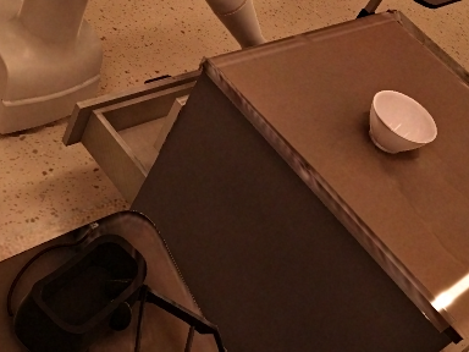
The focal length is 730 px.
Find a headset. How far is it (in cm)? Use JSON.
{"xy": [88, 313], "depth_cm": 94.8}
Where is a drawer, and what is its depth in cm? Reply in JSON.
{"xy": [176, 110], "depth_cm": 142.4}
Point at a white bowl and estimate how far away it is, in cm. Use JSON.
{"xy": [395, 110], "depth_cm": 136.3}
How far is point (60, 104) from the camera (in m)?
2.221
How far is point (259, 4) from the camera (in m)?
3.249
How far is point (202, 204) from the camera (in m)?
1.453
